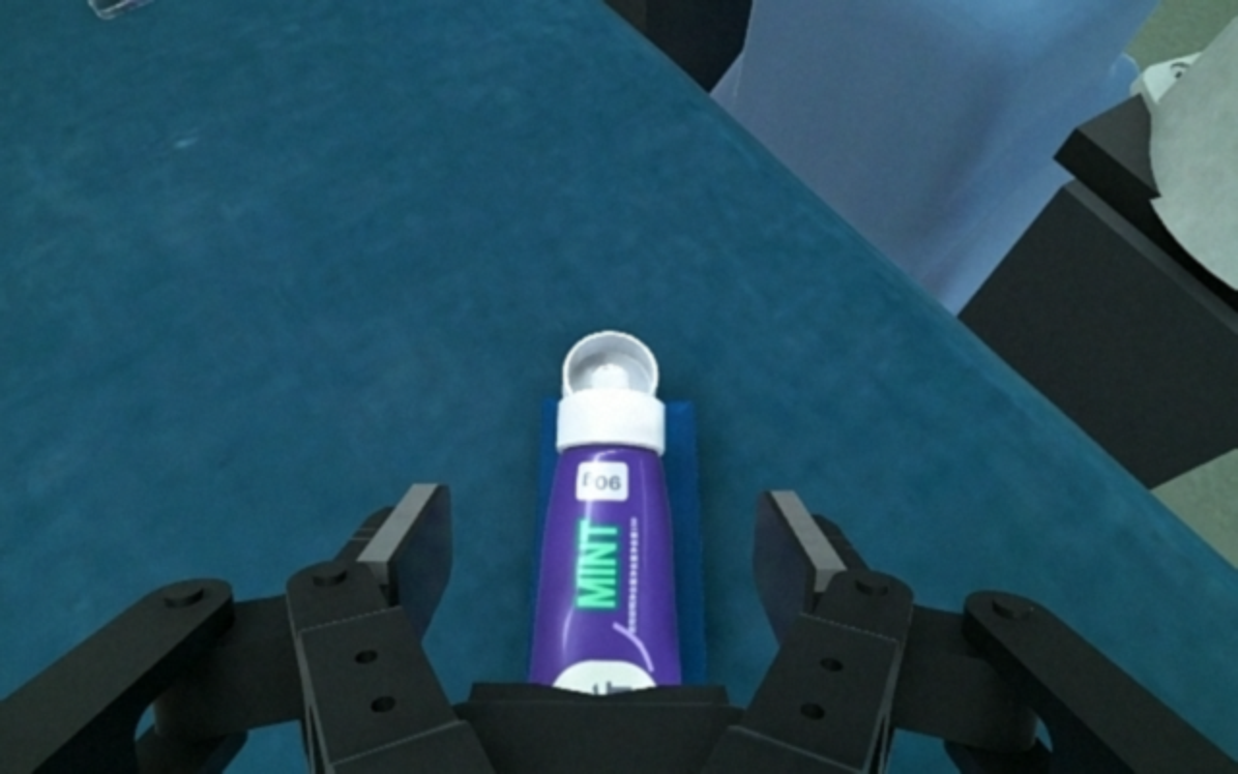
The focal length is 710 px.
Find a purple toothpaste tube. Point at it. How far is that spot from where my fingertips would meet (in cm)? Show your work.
Where the fingertips would meet: at (603, 530), depth ≈ 15.3 cm
Purple toothpaste tube: at (592, 502), depth ≈ 19.5 cm
Ahead = object depth − fingertip depth = 19.5 − 15.3 = 4.2 cm
Right of the fingertips ≈ -0.4 cm
Down from the fingertips ≈ 0.1 cm
Straight-line distance = √(ahead² + right² + down²) = √(4.2² + (-0.4)² + 0.1²) = 4.2 cm
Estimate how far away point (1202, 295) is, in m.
0.317
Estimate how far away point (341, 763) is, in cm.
6.2
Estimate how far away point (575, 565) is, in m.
0.193
